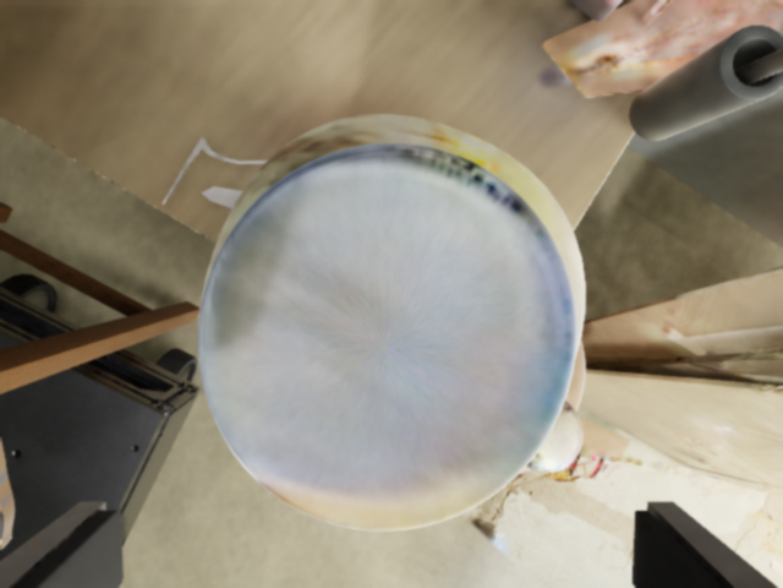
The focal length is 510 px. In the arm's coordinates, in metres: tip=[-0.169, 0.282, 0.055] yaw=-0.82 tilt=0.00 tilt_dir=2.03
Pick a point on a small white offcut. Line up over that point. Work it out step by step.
Small white offcut: pixel (222, 196)
Going straight down, the gripper lands at: (380, 469)
Gap right in the picture ≈ -0.082 m
Gap up in the picture ≈ 0.074 m
Picture right, in the arm's axes = (cos(yaw), sin(yaw)) = (cos(-0.82), sin(-0.82)) = (0.682, -0.731)
Picture up, in the arm's axes = (-sin(yaw), cos(yaw)) = (0.731, 0.682)
Move = gap right · picture right + gap up · picture up = -0.082 · (0.682, -0.731) + 0.074 · (0.731, 0.682) = (-0.002, 0.110) m
New position = tip + move = (-0.169, 0.282) + (-0.002, 0.110) = (-0.171, 0.392) m
Length of the move = √((-0.002)² + 0.110²) = 0.110 m
Lined up already (within 0.02 m)? 0.110 ≥ 0.02, so no
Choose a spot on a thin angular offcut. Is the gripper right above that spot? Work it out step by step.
Thin angular offcut: pixel (196, 150)
Going straight down, the gripper lands at: (380, 469)
Gap right in the picture ≈ -0.094 m
Gap up in the picture ≈ 0.096 m
Picture right, in the arm's axes = (cos(yaw), sin(yaw)) = (cos(-0.82), sin(-0.82)) = (0.682, -0.731)
Picture up, in the arm's axes = (-sin(yaw), cos(yaw)) = (0.731, 0.682)
Move = gap right · picture right + gap up · picture up = -0.094 · (0.682, -0.731) + 0.096 · (0.731, 0.682) = (0.006, 0.134) m
New position = tip + move = (-0.169, 0.282) + (0.006, 0.134) = (-0.163, 0.416) m
Length of the move = √(0.006² + 0.134²) = 0.134 m
Lined up (within 0.02 m)? 0.134 ≥ 0.02, so no
